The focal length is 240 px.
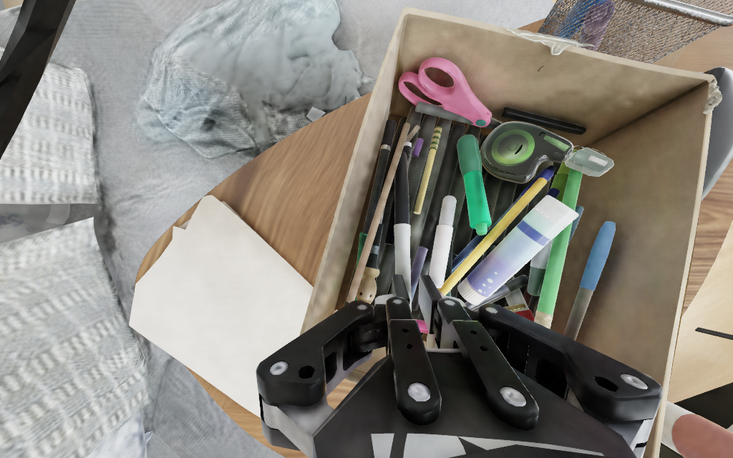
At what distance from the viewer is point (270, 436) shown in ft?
0.259

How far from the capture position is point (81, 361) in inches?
17.76

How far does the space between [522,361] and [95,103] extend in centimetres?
113.4

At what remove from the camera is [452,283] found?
172mm

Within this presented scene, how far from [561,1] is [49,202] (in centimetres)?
101.5

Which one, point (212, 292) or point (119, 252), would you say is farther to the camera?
point (119, 252)

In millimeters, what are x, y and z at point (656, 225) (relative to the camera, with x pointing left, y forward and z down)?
(-188, 153, -3)

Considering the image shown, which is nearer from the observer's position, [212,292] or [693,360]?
[212,292]

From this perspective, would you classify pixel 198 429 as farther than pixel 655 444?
Yes

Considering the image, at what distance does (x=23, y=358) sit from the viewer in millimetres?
401

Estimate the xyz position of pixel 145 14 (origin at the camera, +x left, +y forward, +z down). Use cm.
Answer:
(68.2, 72.7, -66.2)

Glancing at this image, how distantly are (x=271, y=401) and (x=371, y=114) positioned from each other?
15.3 cm

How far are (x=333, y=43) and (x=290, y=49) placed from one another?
0.450 ft

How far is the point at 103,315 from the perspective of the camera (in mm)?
497

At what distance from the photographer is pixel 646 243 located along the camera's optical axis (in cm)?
15.5

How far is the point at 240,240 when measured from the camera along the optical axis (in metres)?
0.232

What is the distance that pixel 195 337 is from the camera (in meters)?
0.226
